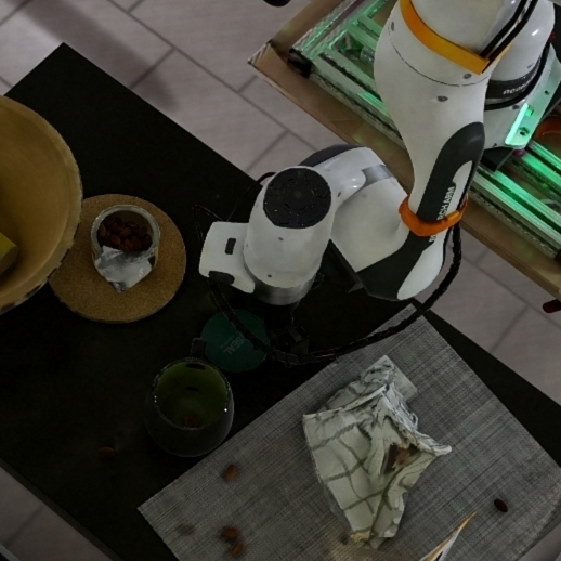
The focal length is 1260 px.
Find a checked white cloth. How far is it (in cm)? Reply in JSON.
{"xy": [344, 439], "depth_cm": 148.8}
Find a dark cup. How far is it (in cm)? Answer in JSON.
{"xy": [164, 405], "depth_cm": 152.7}
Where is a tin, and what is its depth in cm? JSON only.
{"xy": [133, 239], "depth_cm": 158.6}
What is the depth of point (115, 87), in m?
1.730
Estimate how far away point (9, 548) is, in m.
2.182
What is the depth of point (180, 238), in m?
1.633
